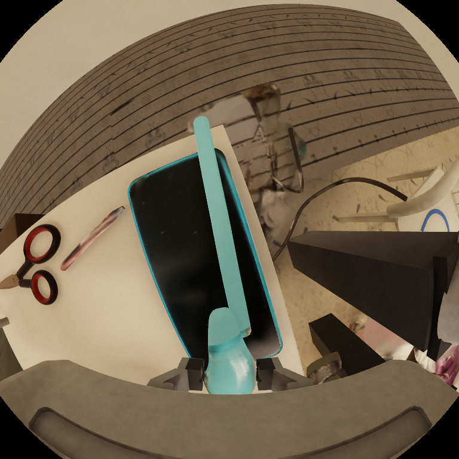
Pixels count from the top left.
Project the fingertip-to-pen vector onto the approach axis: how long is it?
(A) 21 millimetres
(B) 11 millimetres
A
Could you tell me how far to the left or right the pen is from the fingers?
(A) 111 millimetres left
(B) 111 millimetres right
A
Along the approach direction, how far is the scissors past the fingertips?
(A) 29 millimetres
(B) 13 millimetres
A
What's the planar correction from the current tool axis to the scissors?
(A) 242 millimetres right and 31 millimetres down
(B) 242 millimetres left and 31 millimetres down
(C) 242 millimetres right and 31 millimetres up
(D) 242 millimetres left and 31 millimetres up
D
